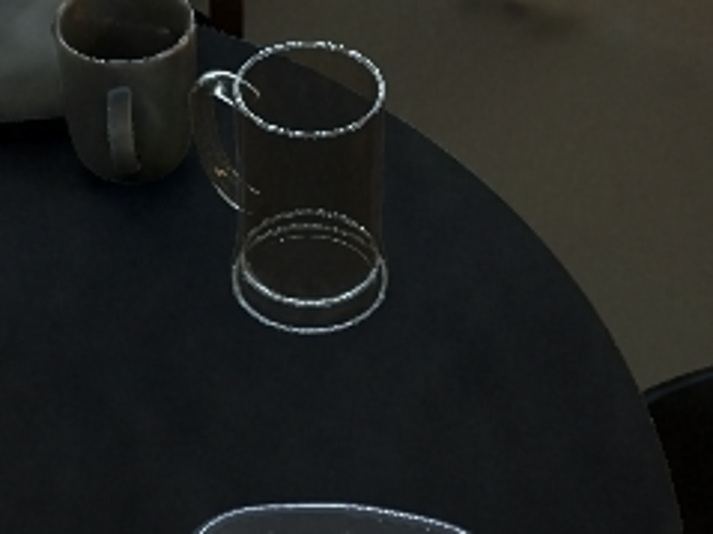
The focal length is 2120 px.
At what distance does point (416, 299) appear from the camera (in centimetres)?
131.2

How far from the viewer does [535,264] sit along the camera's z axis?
4.384 feet

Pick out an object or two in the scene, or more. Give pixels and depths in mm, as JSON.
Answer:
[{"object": "gray mug", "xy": [132, 93], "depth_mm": 1319}, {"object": "clear glass mug", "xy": [287, 105], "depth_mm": 1277}]

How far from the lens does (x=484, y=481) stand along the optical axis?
3.952 ft

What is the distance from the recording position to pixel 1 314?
1.299m

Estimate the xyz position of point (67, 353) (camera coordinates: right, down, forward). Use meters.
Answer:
(-0.173, 0.052, 1.275)

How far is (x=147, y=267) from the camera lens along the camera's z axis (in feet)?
4.366

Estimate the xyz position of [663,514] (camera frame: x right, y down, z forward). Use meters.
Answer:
(0.172, 0.139, 1.188)

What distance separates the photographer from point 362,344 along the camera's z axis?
1.283 meters

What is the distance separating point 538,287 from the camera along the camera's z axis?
132.1 cm

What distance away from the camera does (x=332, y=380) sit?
4.138 feet
